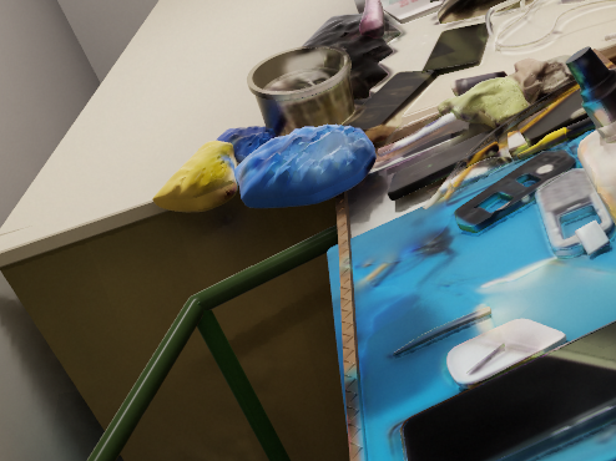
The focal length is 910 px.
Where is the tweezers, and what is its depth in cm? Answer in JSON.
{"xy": [480, 312], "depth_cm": 67.5}
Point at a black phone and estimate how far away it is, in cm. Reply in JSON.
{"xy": [485, 440], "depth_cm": 54.6}
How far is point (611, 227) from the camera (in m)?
0.693
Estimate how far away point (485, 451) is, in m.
0.537
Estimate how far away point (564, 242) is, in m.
0.704
